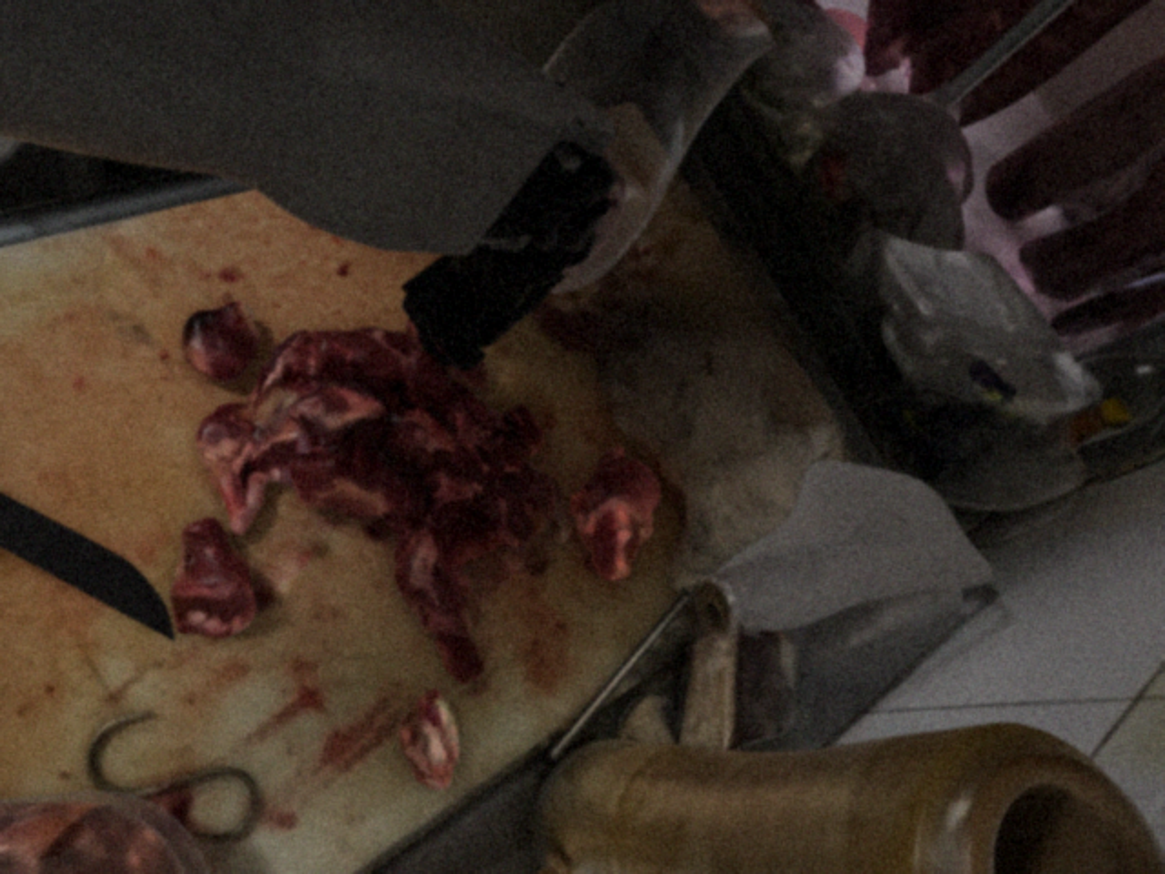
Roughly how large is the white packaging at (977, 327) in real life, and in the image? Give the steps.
True size: about 28.3 cm
Opposite edges: (831, 292), (1068, 350)
Apparent size = sqrt((1068 - 831)^2 + (350 - 292)^2) = 244 px
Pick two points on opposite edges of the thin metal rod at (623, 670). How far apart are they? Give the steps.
True size: about 16.5 cm
Opposite edges: (551, 757), (686, 597)
Apparent size = sqrt((686 - 551)^2 + (757 - 597)^2) = 209 px
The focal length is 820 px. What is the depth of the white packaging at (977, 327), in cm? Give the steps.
Distance = focal length * true size / apparent size = 820 * 28.3 / 244 = 95.1 cm
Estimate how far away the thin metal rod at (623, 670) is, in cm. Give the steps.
Distance = focal length * true size / apparent size = 820 * 16.5 / 209 = 64.7 cm
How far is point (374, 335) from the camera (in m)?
0.617
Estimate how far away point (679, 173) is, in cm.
84.6
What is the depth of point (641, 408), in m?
0.697
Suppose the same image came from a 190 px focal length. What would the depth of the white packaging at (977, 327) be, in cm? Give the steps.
Distance = focal length * true size / apparent size = 190 * 28.3 / 244 = 22.0 cm
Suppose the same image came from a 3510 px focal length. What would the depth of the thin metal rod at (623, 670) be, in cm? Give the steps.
Distance = focal length * true size / apparent size = 3510 * 16.5 / 209 = 277.1 cm
